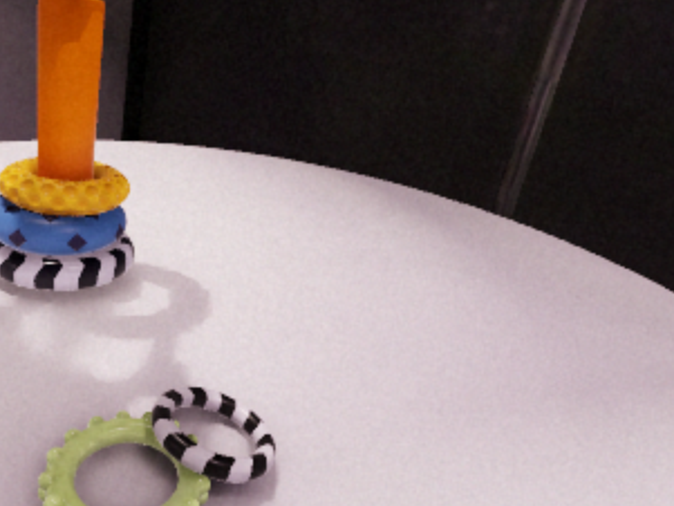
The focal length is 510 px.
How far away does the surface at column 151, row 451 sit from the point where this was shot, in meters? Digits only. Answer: 0.225
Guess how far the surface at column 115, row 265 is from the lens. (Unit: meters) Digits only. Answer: 0.335
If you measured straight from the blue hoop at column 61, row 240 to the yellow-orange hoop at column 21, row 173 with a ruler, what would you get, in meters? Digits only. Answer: 0.053
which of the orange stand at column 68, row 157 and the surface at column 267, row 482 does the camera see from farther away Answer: orange stand at column 68, row 157
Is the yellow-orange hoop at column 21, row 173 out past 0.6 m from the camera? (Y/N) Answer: N
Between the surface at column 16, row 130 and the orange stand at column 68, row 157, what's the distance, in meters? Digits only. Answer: 1.666
